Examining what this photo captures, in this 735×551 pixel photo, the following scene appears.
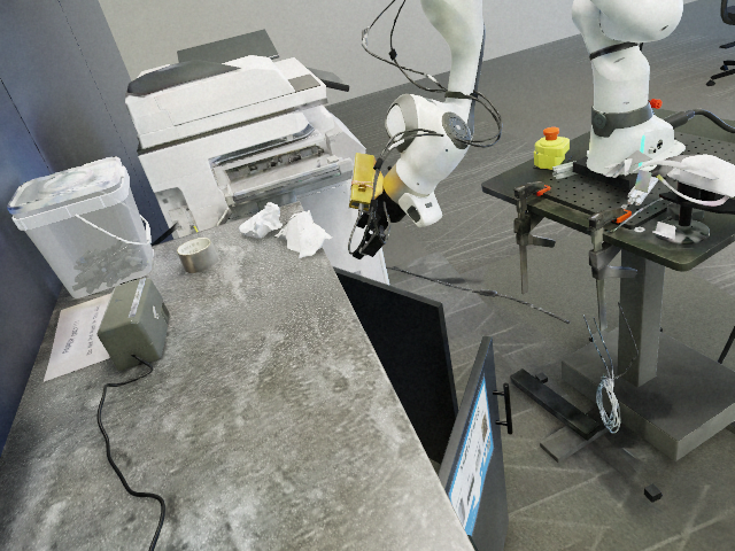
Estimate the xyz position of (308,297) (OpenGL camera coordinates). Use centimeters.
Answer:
(-11.8, -4.5, -111.6)

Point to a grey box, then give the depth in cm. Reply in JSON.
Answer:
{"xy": [137, 301], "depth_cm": 103.6}

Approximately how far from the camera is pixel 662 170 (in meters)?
1.080

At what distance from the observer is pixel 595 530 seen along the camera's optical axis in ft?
4.863

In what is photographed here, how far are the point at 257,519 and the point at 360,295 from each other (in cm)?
84.5

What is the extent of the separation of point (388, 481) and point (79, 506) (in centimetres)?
44.0

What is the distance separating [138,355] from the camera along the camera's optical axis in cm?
102.4

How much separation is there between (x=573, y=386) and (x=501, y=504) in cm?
62.5

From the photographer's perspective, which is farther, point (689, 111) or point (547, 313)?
point (547, 313)

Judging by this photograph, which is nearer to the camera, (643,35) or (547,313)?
(643,35)

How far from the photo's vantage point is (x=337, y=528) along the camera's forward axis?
676 mm

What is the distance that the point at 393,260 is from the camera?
9.348 ft

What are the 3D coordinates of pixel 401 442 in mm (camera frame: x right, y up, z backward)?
(47, -230, -767)

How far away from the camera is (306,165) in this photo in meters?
1.888

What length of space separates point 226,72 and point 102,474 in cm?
122.7

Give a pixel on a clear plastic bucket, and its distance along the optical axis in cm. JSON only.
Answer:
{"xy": [102, 256], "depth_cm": 126.7}

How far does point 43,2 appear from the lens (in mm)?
2062

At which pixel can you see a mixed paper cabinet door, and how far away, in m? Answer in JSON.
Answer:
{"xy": [476, 433], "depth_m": 1.079}

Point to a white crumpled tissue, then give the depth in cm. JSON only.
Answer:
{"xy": [303, 240], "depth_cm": 124.9}

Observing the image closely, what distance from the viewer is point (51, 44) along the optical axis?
1.987 m

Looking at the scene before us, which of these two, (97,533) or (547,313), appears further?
(547,313)
